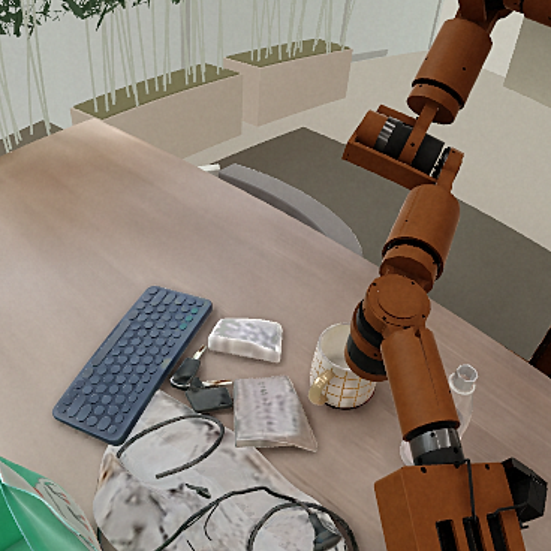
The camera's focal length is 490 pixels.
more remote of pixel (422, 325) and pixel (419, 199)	Pixel (419, 199)
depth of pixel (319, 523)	48.5 centimetres
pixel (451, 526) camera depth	31.6 centimetres
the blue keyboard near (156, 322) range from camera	71.8 centimetres
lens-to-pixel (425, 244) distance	51.9 centimetres
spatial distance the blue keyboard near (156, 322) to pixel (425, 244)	40.5 centimetres
